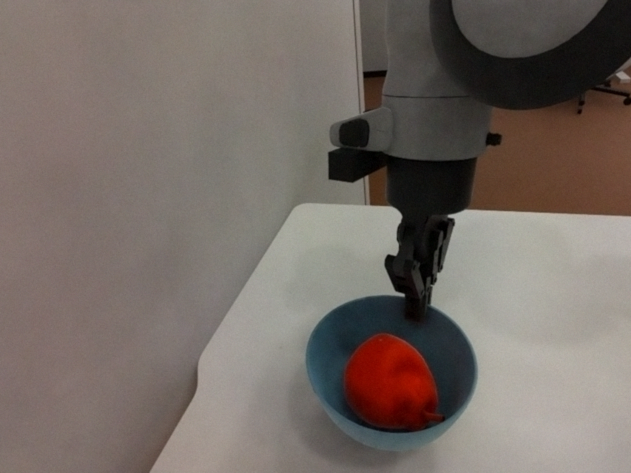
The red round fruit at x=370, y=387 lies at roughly 34.0 cm from the camera.
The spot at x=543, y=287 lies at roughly 53.6 cm from the camera.
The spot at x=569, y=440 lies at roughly 37.4 cm from the camera.
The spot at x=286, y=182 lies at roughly 75.3 cm from the camera.
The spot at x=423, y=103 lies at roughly 29.1 cm from the camera.
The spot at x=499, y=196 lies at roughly 211.2 cm from the camera.
